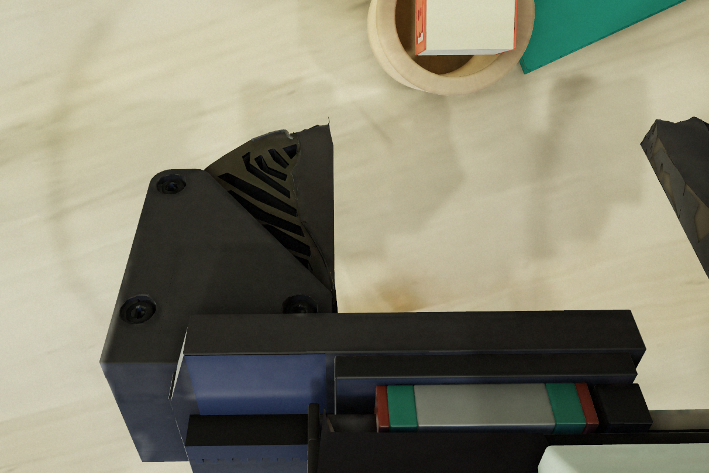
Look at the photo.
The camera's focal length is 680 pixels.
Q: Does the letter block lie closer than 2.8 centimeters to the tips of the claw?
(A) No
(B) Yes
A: (A) No
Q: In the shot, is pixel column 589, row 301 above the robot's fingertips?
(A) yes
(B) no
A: (B) no
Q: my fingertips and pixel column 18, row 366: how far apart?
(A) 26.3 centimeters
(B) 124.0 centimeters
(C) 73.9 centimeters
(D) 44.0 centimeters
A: (A) 26.3 centimeters
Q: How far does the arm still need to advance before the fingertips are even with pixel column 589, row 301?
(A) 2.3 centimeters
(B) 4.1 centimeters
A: (B) 4.1 centimeters
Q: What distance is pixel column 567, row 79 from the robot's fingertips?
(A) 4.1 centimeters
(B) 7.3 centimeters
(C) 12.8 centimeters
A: (C) 12.8 centimeters
